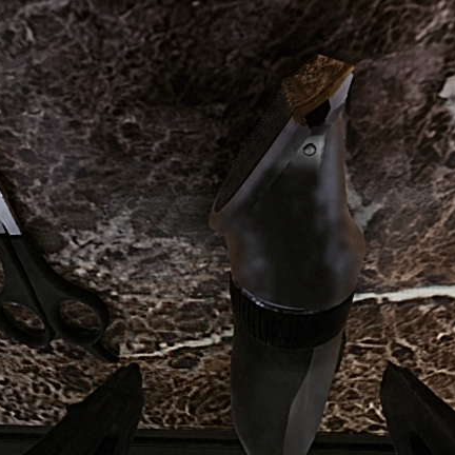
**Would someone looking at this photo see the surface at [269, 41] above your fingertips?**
yes

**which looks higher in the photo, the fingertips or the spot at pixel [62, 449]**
the fingertips

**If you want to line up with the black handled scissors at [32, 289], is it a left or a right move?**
left

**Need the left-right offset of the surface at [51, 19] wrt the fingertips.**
left 6.2 cm

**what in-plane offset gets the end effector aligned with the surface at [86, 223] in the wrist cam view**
left 6.8 cm, then up 2.9 cm

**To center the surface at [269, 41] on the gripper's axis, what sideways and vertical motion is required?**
right 0.1 cm, then up 9.1 cm

